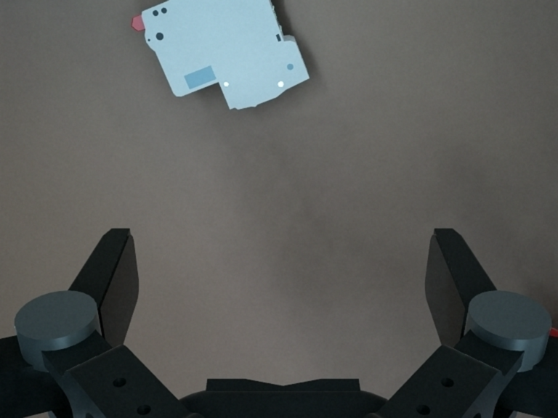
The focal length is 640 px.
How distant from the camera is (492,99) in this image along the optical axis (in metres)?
0.366

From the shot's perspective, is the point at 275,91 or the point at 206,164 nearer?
the point at 275,91

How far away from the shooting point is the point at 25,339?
136 mm

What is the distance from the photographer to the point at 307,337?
0.418 metres

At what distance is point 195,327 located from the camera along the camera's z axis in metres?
0.416

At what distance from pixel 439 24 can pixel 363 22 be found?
0.042 m

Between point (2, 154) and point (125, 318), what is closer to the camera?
point (125, 318)

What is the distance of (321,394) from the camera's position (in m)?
0.127

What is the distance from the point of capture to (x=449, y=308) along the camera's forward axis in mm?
165

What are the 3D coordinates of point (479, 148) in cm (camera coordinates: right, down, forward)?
(11.7, -3.5, 37.6)

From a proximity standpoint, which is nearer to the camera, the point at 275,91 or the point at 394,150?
the point at 275,91

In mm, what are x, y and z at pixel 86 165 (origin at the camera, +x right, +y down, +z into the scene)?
(-113, -26, 379)

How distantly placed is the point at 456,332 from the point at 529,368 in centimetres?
2.2

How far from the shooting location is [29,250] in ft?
1.305

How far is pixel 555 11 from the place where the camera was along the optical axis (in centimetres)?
35.0

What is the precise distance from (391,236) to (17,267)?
233 mm
